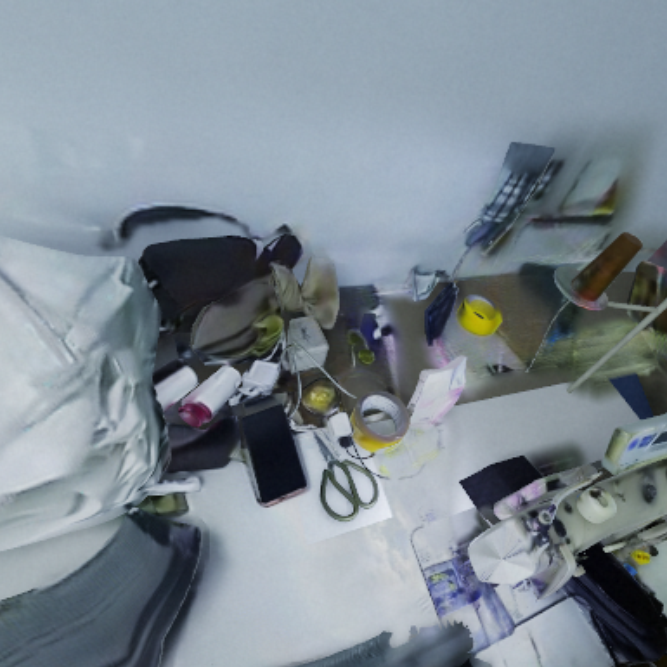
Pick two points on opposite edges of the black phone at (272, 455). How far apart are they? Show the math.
Real size ≈ 15.4 cm
Endpoints: (259, 410), (285, 496)
Size in pixels = √((285 - 259)² + (496 - 410)²) = 90 px
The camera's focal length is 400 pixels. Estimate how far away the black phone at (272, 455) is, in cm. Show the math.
Depth = focal length × real size / size in pixels = 400 × 15.4 / 90 = 68.4 cm
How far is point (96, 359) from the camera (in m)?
0.54
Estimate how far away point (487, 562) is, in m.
0.57
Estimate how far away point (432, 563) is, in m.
0.66
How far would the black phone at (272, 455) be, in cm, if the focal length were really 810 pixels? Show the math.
Depth = focal length × real size / size in pixels = 810 × 15.4 / 90 = 138.6 cm
